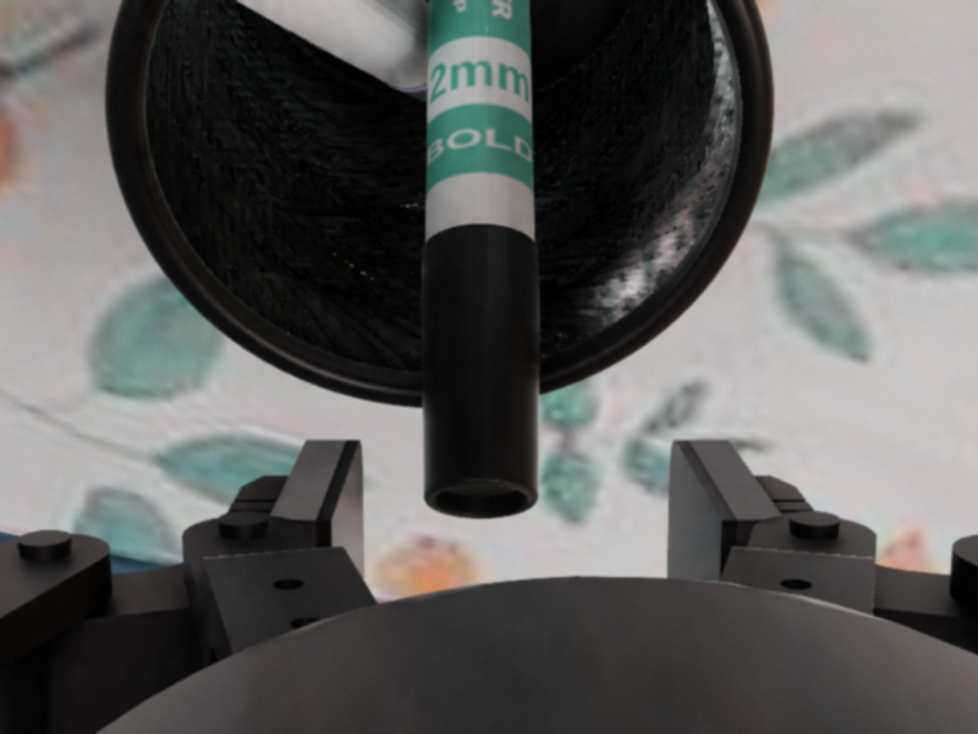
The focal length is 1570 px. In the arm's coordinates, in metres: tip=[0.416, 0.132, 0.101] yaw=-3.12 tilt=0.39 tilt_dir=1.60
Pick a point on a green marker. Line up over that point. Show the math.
Green marker: at (490, 154)
Where the gripper would land: (512, 414)
Gap right in the image: about -0.004 m
Gap up in the image: about 0.023 m
Image right, in the arm's axes = (cos(yaw), sin(yaw)) = (cos(-3.12), sin(-3.12)) = (-1.000, -0.022)
Image up, in the arm's axes = (-sin(yaw), cos(yaw)) = (0.022, -1.000)
Move = gap right * image right + gap up * image up = -0.004 * (-1.000, -0.022) + 0.023 * (0.022, -1.000) = (0.005, -0.023) m
Goal = tip + move = (0.416, 0.132) + (0.005, -0.023) = (0.421, 0.109) m
Length of the move = sqrt(0.005^2 + (-0.023)^2) = 0.024 m
Lined up to begin with (within 0.02 m)? 0.024 >= 0.02, so no
